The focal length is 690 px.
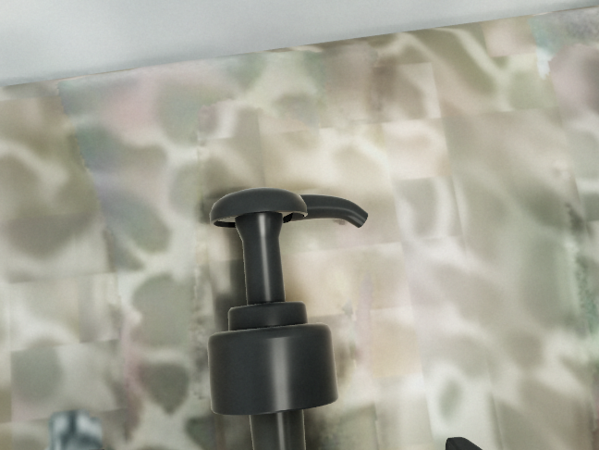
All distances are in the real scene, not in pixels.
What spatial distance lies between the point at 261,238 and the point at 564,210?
9.2cm

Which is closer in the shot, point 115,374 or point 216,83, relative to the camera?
point 115,374

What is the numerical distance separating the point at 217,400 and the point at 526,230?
3.95 inches

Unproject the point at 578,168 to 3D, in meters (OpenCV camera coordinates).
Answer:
(0.082, -0.017, 0.205)

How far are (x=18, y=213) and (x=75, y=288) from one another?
0.089ft

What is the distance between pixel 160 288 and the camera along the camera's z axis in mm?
188

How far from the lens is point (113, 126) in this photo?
0.20 m

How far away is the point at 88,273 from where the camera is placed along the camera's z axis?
188 mm

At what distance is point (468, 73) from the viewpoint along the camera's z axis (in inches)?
8.26

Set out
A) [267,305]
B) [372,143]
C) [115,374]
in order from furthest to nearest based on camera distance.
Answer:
[372,143] > [115,374] > [267,305]

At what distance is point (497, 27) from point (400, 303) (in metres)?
0.09

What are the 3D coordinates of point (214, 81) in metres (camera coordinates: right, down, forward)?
(-0.025, -0.043, 0.204)

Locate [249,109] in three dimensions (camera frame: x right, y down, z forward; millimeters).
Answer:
(-15, -34, 202)

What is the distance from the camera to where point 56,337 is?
183 mm

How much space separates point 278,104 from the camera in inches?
8.00

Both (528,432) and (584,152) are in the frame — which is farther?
(584,152)

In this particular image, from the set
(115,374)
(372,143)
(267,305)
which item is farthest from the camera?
(372,143)

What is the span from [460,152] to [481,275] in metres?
0.04

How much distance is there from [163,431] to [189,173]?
7.0cm

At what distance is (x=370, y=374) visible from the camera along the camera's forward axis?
186 mm

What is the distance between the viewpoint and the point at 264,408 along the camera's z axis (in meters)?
0.15

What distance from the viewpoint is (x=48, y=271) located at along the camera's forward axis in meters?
0.19
